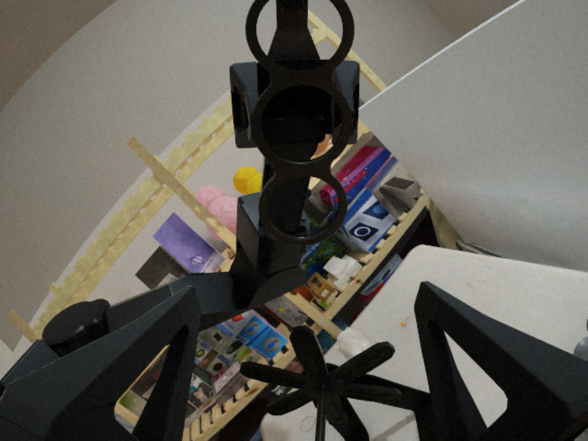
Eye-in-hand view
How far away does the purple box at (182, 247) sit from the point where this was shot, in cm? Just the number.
108.4
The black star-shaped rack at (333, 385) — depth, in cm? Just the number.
40.1
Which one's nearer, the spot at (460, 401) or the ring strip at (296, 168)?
spot at (460, 401)
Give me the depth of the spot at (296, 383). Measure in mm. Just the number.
412
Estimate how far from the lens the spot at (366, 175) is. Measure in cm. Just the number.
129.2
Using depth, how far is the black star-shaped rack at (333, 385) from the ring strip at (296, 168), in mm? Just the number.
361
